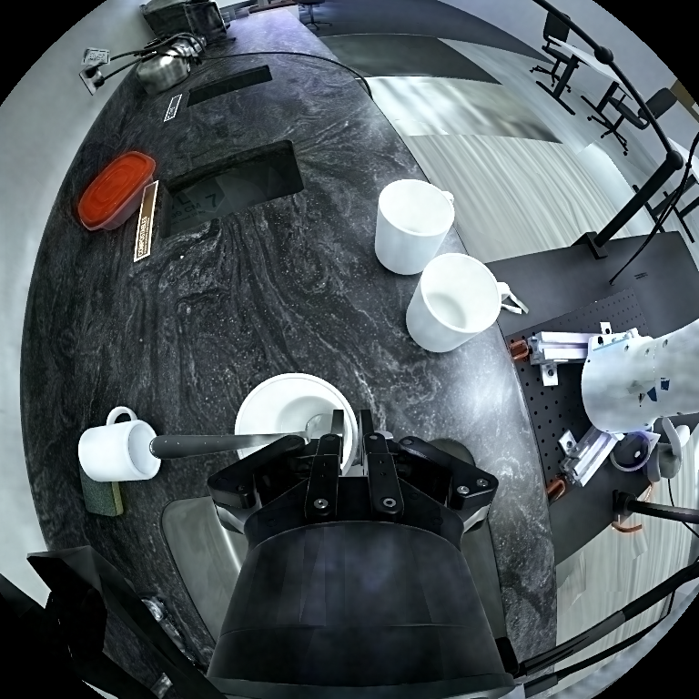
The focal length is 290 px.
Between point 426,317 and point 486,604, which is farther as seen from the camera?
point 486,604

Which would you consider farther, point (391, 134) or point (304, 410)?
point (391, 134)

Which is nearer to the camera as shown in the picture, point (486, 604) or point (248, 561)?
point (248, 561)

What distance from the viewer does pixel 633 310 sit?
1.479 ft

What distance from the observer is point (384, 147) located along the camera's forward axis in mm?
398

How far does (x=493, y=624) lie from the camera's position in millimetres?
265

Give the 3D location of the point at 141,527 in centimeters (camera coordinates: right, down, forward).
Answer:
(-26.9, 23.0, 26.2)

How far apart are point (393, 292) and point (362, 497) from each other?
26.3 centimetres

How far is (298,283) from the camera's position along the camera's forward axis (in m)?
0.34

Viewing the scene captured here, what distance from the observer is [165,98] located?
0.49 meters

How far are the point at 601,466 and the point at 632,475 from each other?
146mm

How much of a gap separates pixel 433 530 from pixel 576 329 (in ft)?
1.78

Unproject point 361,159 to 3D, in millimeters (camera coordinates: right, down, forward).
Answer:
(19, -294, 389)

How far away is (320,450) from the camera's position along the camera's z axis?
14.1 centimetres

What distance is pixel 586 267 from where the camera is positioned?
48.7cm

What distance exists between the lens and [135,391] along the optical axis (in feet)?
1.00

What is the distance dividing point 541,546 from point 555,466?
171 mm

